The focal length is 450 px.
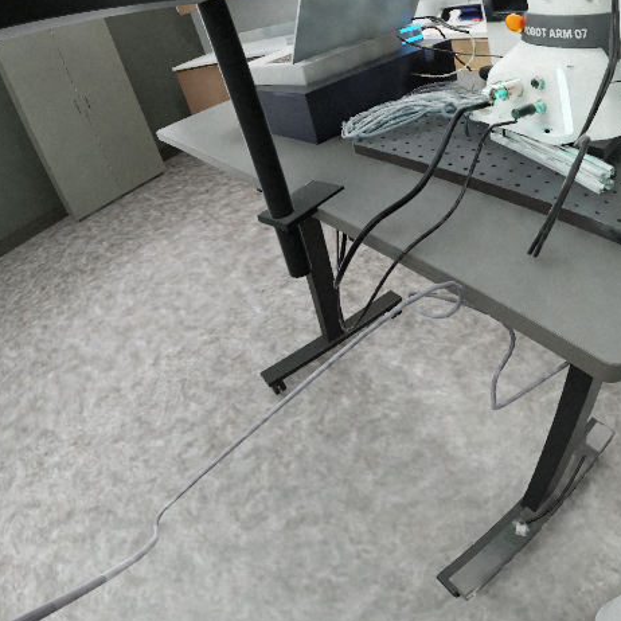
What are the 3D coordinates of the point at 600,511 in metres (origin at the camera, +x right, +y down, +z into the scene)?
(0.805, 0.567, 0.984)

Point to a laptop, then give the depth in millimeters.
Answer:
[378, 3], 676 millimeters

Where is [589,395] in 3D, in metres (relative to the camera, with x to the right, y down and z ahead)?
(0.481, 0.160, 0.669)

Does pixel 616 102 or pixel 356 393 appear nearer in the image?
pixel 616 102

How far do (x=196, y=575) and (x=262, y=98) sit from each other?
124.7 centimetres

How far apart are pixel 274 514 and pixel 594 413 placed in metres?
1.020

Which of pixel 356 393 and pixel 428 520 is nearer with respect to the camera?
pixel 428 520

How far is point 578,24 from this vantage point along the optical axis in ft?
1.157

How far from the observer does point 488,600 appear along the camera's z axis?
0.916 m

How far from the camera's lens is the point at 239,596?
106.3 cm

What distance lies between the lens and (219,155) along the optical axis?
799 millimetres

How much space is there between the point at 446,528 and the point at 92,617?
1042 millimetres

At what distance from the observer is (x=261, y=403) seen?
160.7 cm

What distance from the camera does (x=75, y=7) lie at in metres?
0.160

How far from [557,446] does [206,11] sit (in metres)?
0.925

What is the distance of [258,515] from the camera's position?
1.260m

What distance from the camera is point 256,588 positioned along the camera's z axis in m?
1.077

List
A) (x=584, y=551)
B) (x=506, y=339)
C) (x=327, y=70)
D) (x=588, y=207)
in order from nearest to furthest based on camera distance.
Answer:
(x=588, y=207) < (x=327, y=70) < (x=584, y=551) < (x=506, y=339)
